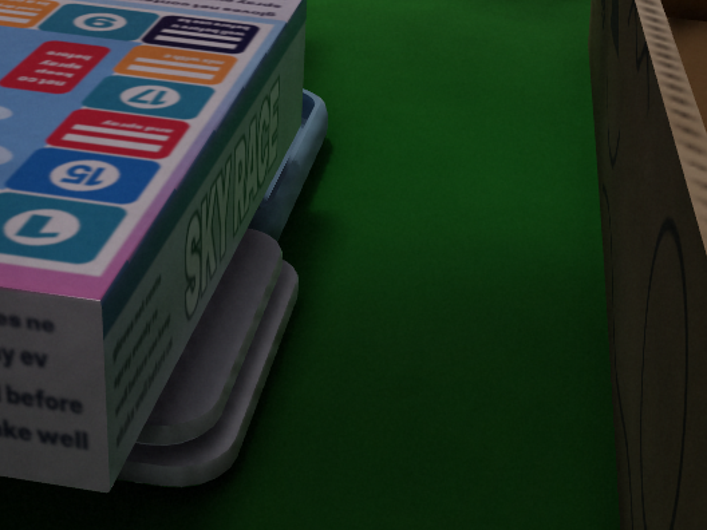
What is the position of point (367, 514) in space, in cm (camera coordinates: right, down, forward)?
(0.2, 3.7, 18.8)

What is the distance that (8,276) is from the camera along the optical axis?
0.488ft

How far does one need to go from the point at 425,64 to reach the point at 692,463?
245 mm

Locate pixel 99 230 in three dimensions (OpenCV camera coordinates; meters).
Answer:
(-0.032, -0.004, 0.160)

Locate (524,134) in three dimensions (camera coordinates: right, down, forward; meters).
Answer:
(0.043, -0.033, 0.315)

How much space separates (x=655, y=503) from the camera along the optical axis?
0.147 meters

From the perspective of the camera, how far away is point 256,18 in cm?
23.4

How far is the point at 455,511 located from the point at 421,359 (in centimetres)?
4.1

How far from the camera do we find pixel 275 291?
231 mm

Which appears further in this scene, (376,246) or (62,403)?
(376,246)

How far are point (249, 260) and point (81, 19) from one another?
0.053 m

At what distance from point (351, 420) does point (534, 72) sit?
175 millimetres

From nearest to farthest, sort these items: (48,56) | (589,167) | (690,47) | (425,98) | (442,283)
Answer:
(48,56), (442,283), (589,167), (425,98), (690,47)

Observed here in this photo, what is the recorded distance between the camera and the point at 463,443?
0.205 m

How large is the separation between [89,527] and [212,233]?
0.157 feet

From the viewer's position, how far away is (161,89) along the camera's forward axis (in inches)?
7.92

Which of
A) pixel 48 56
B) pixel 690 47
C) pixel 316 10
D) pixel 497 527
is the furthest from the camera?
pixel 316 10

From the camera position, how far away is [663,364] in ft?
0.480

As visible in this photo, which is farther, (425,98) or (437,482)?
(425,98)

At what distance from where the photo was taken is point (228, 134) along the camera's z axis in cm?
19.8

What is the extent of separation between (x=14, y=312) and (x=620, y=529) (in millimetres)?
95

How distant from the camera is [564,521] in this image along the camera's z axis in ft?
0.622

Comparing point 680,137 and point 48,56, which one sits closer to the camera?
point 680,137
